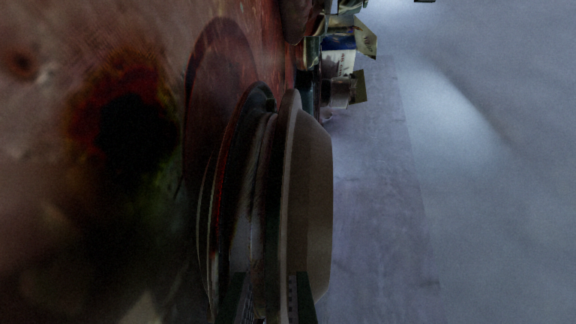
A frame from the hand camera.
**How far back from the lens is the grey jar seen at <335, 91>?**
72.5 cm

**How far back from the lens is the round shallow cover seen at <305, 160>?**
12.6 cm

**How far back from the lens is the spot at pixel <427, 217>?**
70.5 cm

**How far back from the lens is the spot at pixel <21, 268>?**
5.6 cm

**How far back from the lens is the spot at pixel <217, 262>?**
9.7 cm

